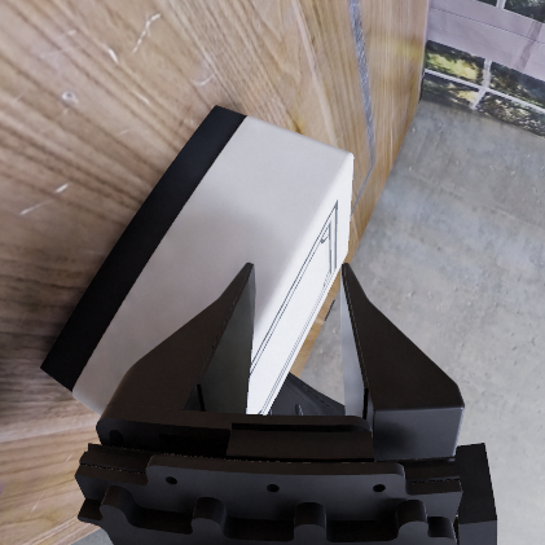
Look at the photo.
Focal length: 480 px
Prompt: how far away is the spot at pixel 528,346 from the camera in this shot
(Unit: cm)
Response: ~87.2 centimetres.

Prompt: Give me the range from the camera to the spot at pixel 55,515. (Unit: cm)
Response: ~25.6 centimetres.

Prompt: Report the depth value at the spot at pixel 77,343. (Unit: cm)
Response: ~20.2 centimetres.

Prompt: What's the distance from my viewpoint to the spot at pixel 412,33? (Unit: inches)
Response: ~24.5 inches.

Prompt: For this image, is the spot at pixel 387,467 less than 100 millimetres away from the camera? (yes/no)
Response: Yes.

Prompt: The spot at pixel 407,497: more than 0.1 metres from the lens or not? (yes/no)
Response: No.

